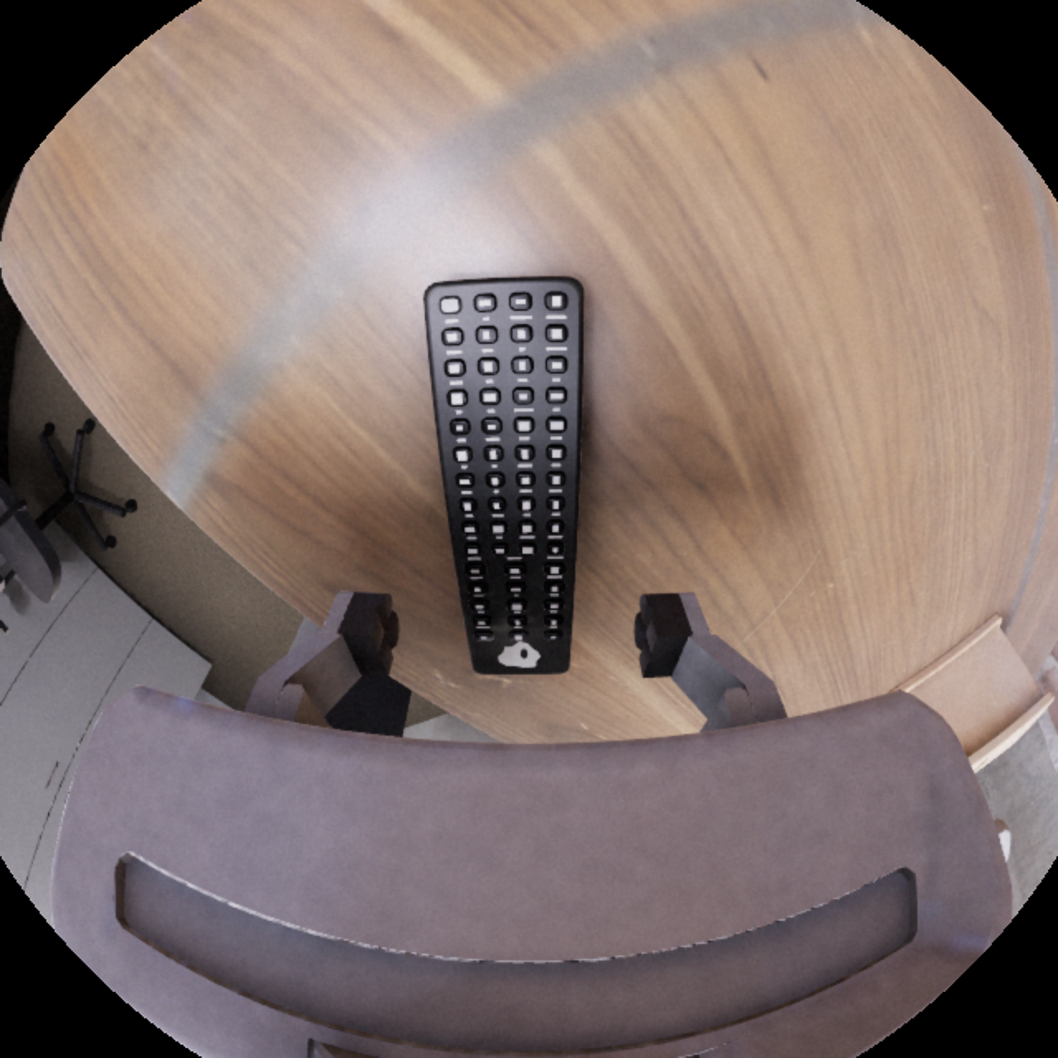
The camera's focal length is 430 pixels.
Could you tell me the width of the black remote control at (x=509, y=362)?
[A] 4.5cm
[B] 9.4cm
A
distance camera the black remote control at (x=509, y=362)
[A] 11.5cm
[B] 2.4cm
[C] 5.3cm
A
